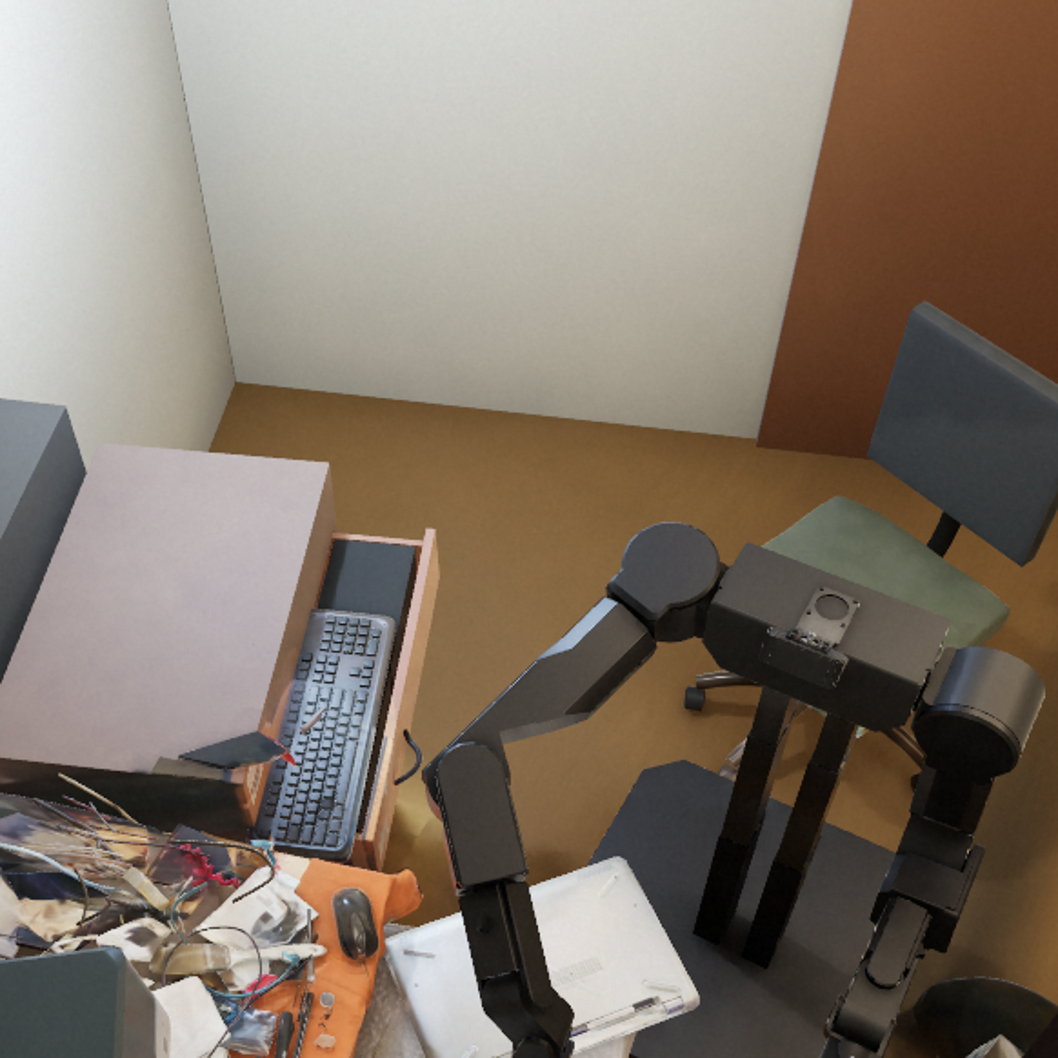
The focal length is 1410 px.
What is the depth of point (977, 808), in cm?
176.2
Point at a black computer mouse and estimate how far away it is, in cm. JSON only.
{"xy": [355, 944], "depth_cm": 185.8}
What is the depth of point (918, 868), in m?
1.886
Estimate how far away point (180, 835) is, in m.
1.958
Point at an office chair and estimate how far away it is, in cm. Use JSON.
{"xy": [958, 457], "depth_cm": 266.1}
